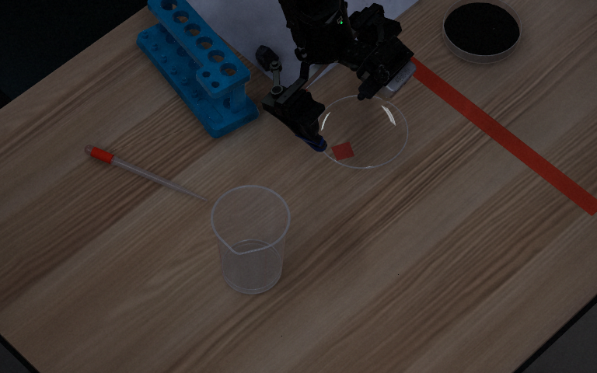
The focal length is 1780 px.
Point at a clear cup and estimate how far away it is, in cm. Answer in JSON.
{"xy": [256, 249], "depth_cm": 169.8}
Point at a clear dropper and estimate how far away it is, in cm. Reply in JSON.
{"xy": [100, 154], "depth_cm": 186.5}
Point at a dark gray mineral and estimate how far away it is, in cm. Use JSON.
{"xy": [263, 54], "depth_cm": 193.1}
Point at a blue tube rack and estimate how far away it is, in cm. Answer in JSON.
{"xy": [190, 81], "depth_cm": 191.8}
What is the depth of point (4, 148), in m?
1.881
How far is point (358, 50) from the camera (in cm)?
174.8
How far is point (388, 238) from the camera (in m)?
1.820
